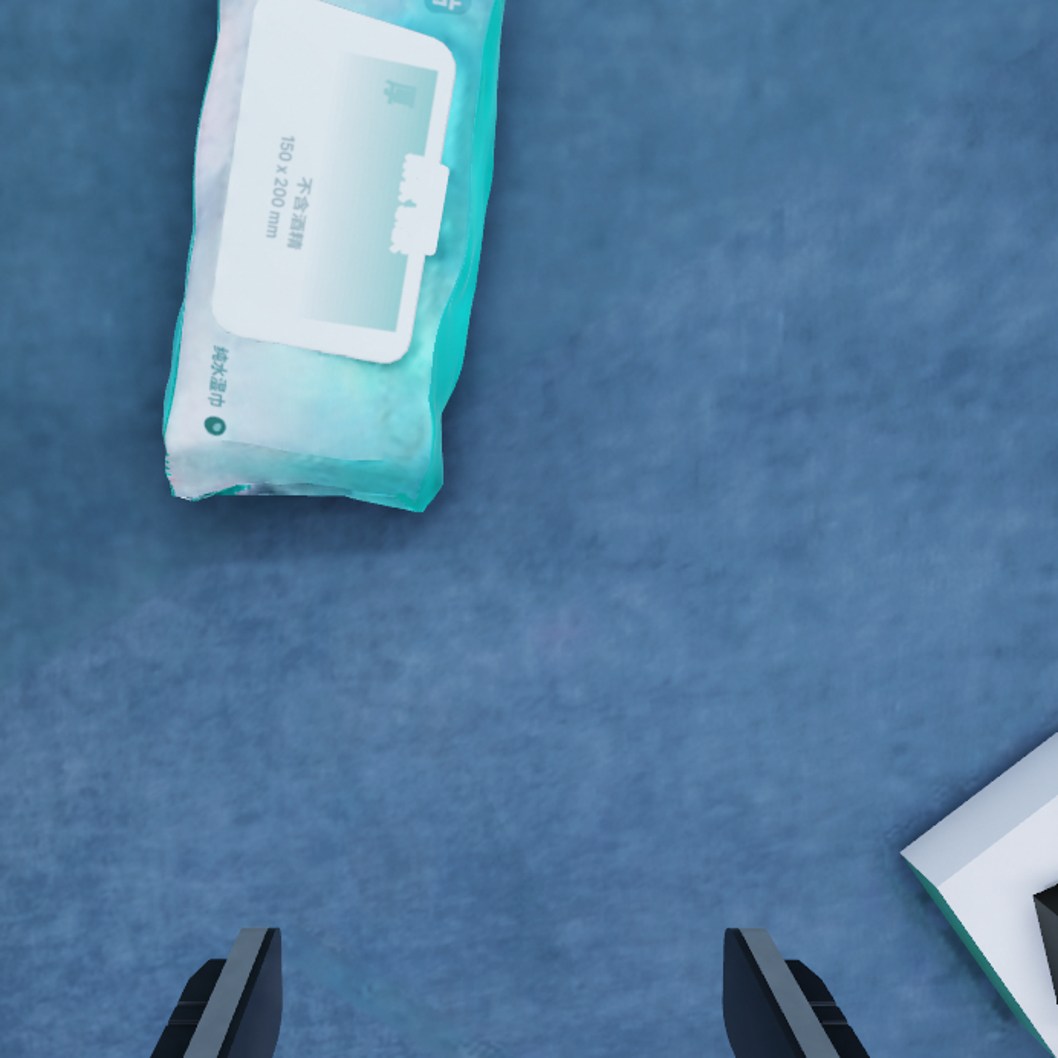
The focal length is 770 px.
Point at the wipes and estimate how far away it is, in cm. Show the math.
Pixel: (347, 94)
Opposite edges: (192, 183), (484, 216)
Apparent size = √((484 - 192)² + (216 - 183)²) = 294 px
True size ≈ 9.9 cm
Depth = focal length · true size / apparent size = 770 · 9.9 / 294 = 25.9 cm
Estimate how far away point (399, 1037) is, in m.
0.33
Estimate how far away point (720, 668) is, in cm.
32.8
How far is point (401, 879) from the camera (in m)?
0.33
